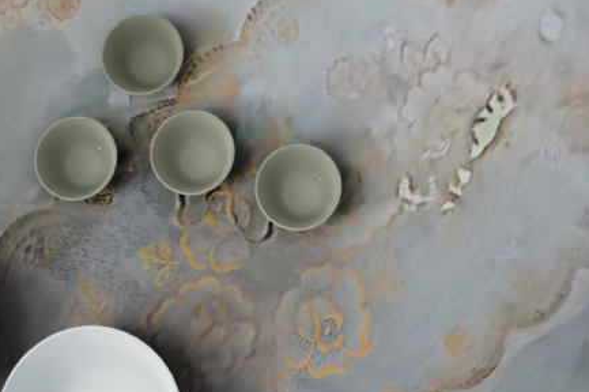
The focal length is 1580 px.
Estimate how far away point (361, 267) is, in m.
1.13
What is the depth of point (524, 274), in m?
1.11
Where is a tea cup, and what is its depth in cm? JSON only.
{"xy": [280, 188], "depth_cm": 114.9}
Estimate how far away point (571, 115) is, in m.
1.14
